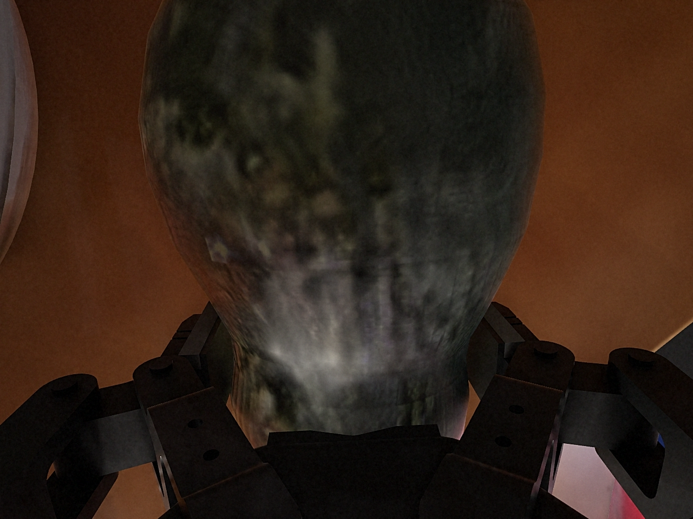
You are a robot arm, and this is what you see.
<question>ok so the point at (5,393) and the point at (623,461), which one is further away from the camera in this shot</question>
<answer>the point at (5,393)</answer>
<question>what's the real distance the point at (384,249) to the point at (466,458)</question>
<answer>about 3.5 centimeters</answer>
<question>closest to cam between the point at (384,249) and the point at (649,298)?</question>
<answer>the point at (384,249)</answer>
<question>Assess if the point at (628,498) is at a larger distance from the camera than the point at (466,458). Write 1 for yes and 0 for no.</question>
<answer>1</answer>
